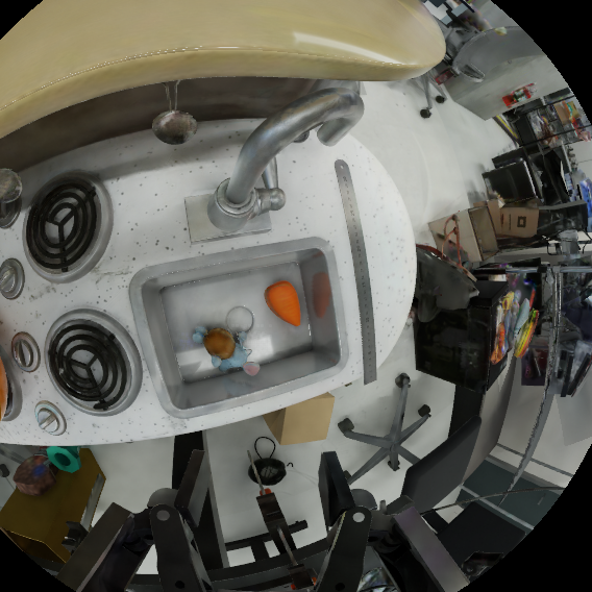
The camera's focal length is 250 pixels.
**Question:** Measured only along the gripper's pointing direction, how far away from the fingertips is the sink seen at (x=175, y=315)?
**Answer:** The remaining forward travel before the fingers are even with the sink seen at (x=175, y=315) is 220 mm.

**Question:** Quick check: the faucet seen at (x=312, y=115) or the orange toy food, which is closer to the claw?
**Answer:** Of the orange toy food and the faucet seen at (x=312, y=115), the fingertips are closer to the faucet.

**Question:** Given the gripper's current pointing direction, how far ahead of the fingertips is the metal ruler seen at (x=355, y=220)?
**Answer:** The gripper's remaining advance to be level with the metal ruler is 244 mm.

**Question:** Need to know: does aligning with the surface at (x=348, y=114) require a leftward move of the jaws?
**Answer:** no

